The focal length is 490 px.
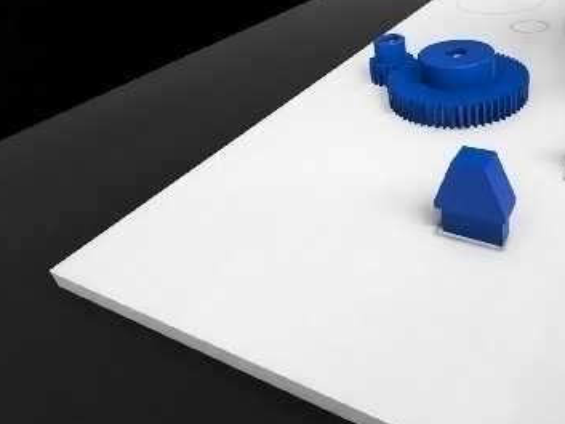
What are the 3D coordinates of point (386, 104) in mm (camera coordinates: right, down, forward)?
(51, -50, 209)

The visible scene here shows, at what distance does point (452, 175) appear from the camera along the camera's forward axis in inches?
4.79

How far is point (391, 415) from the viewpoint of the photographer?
103mm

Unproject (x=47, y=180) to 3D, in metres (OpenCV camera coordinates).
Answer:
(-0.087, -0.018, 0.235)

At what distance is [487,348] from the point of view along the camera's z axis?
10.7cm

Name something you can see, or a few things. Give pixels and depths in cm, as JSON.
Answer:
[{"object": "blue disc", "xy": [490, 93], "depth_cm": 17.5}]

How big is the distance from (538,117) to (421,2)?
21.5cm

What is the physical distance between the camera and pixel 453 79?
0.591 feet

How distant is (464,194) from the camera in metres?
0.123

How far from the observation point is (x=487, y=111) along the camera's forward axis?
0.570 ft

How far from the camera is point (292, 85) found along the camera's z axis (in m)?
0.264

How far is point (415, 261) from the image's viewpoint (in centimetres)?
13.3
